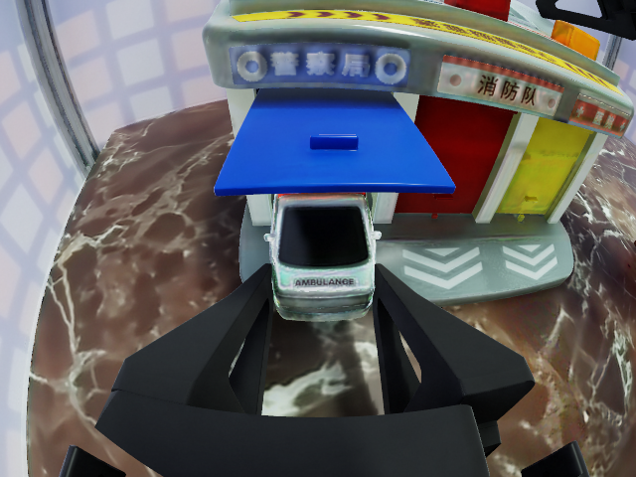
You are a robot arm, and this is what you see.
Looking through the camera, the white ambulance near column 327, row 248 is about 11.3 centimeters away.
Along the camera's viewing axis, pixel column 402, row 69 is 8.2 centimeters out.
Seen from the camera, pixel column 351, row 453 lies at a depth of 3.7 centimeters.
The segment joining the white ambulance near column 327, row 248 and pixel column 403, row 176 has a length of 5.6 centimeters.
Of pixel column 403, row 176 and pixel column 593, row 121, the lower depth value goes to pixel column 403, row 176.
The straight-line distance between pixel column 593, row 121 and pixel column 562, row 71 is 3.6 centimeters.
